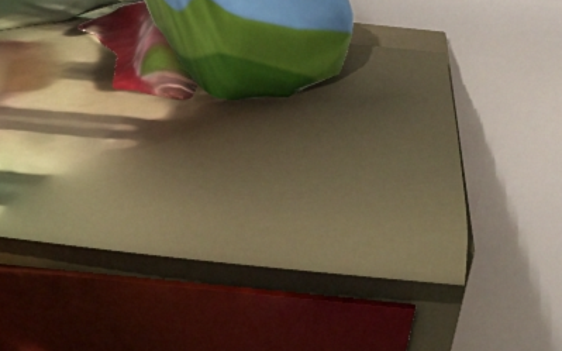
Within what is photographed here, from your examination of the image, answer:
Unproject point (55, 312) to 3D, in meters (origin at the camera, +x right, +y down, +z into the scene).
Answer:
(-0.180, 0.109, 0.941)

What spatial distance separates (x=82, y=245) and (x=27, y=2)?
0.286 metres

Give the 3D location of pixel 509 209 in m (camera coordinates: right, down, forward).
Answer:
(0.252, 0.037, 1.295)

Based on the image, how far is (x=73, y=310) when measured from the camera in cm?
93.9

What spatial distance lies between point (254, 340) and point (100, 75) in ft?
0.845

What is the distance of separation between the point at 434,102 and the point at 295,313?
225 millimetres

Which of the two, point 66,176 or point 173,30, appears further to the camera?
point 173,30

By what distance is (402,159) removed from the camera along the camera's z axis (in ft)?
3.076

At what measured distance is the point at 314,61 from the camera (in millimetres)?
977

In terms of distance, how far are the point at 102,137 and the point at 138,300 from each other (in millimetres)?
132

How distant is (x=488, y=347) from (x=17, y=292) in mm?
685

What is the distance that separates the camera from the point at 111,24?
1056 millimetres

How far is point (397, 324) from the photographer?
93.2cm

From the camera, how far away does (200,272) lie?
3.007 feet

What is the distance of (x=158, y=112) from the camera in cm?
95.3

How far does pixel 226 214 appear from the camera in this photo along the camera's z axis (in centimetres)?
87.1

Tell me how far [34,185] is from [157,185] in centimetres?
9.2

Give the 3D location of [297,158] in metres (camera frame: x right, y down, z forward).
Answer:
(0.013, -0.013, 0.928)

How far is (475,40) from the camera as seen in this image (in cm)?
116.8
